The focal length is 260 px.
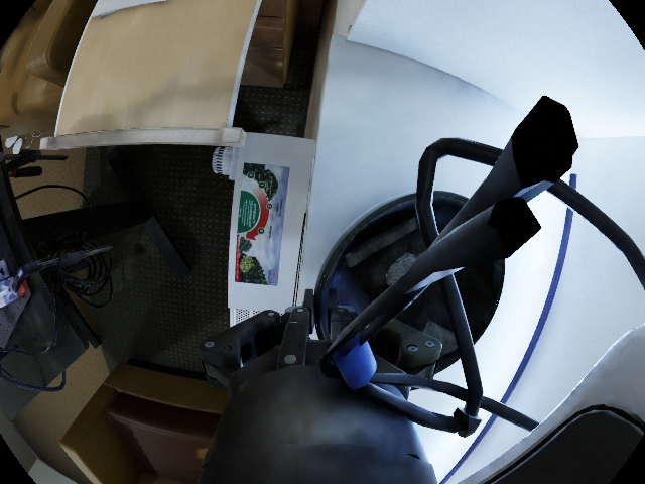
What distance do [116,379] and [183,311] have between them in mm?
530

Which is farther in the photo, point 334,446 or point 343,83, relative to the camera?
point 343,83

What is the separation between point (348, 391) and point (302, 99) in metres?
1.059

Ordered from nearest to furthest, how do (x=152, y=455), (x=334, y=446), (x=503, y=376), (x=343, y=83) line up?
(x=334, y=446) → (x=343, y=83) → (x=503, y=376) → (x=152, y=455)

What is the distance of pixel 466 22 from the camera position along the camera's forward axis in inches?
5.47

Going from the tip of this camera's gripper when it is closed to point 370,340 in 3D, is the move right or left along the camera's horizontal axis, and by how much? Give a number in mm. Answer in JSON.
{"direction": "right", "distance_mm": 32}

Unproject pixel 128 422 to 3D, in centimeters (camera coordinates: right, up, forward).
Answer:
(-79.2, -73.8, 65.5)

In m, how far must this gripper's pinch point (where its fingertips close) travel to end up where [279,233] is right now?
0.228

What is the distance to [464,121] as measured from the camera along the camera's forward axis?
0.251 meters

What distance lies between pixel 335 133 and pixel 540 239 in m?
0.356

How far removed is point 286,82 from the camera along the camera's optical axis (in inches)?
35.44

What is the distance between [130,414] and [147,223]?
0.809 m

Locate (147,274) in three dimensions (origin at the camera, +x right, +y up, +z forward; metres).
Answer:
(-0.791, -0.148, 0.977)

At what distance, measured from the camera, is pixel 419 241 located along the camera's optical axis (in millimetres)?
232

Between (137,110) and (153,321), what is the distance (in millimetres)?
1094

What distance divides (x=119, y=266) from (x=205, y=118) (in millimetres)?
1075

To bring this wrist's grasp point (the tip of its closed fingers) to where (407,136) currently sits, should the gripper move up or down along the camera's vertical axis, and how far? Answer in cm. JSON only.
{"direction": "up", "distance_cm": 15.9}

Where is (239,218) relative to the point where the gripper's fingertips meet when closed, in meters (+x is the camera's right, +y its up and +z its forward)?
(-0.134, 0.087, 0.193)

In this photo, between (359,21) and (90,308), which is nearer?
(359,21)

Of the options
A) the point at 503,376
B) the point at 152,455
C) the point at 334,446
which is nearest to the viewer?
the point at 334,446

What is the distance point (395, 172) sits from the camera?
252mm

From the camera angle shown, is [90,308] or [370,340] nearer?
[370,340]

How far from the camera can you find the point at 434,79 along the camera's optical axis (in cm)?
23.6

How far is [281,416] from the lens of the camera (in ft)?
0.179

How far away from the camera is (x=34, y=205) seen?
79.5 centimetres

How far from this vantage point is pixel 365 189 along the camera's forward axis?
25.1 centimetres

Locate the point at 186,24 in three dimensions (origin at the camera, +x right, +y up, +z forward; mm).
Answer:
(-200, 320, 247)
